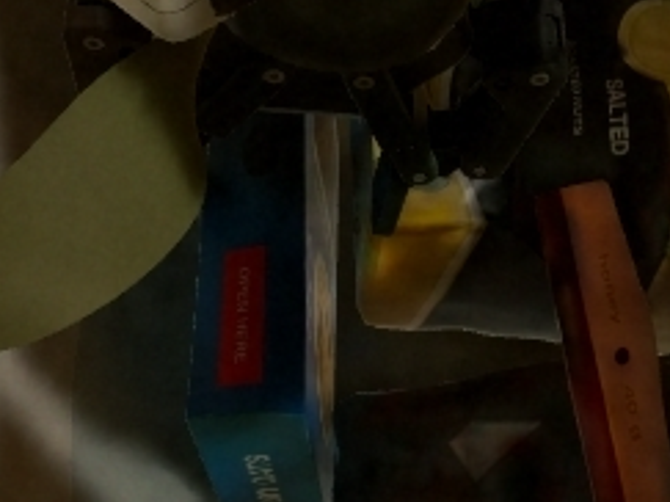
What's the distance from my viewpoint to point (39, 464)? 34.7 cm
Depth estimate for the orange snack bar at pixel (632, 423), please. 42.7 cm
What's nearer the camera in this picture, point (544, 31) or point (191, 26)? point (191, 26)
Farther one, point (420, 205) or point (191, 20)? point (420, 205)
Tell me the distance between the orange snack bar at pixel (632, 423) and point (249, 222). 15.1 cm
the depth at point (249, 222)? 40.7 cm
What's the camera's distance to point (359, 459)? 48.0 cm
